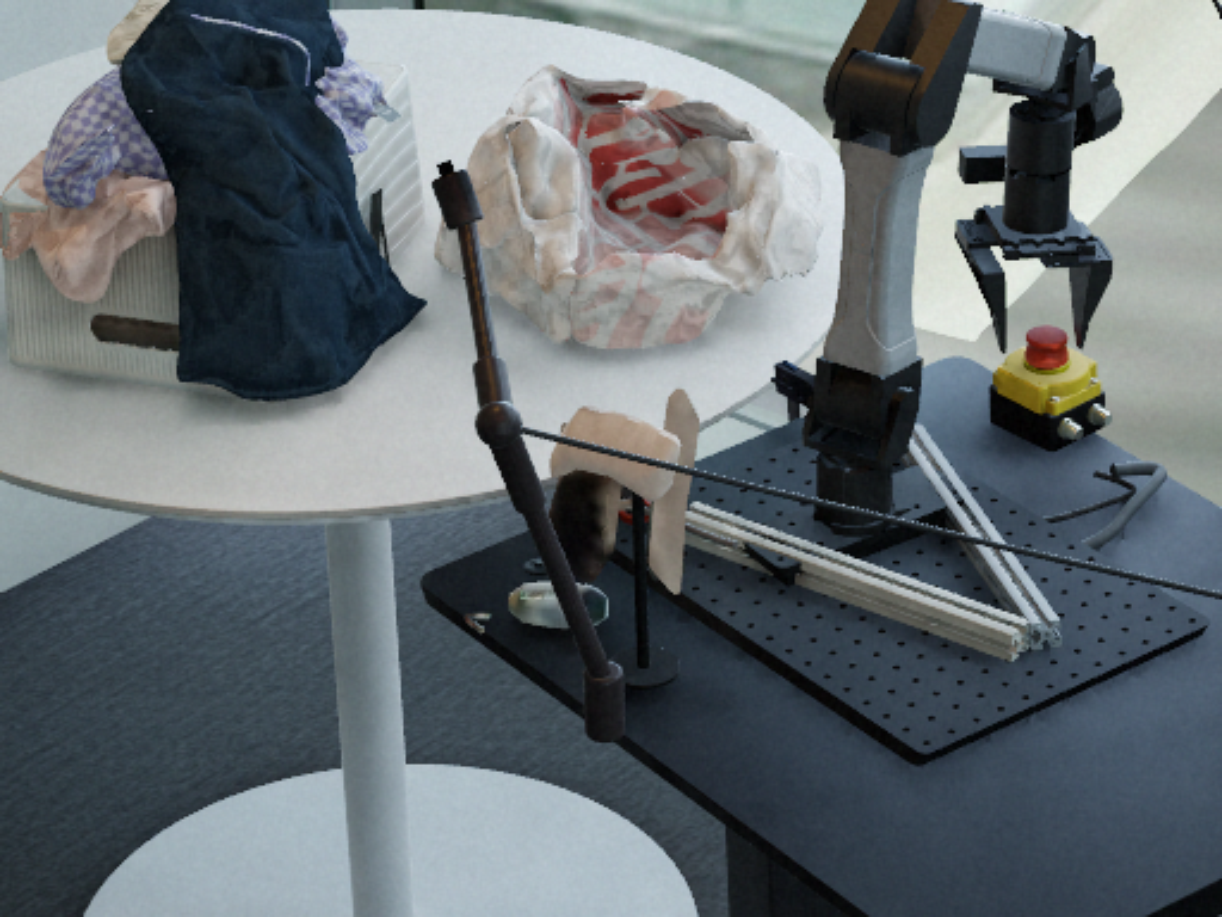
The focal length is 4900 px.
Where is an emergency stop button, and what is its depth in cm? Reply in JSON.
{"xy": [1051, 402], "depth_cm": 423.4}
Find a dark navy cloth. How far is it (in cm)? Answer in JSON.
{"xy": [273, 242], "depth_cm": 428.9}
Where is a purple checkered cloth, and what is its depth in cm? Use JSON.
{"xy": [108, 118], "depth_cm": 434.3}
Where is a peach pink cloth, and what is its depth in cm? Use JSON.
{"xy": [87, 237], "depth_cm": 431.1}
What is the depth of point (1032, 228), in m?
4.21
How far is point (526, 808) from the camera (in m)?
5.26
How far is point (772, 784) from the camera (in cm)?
382.5
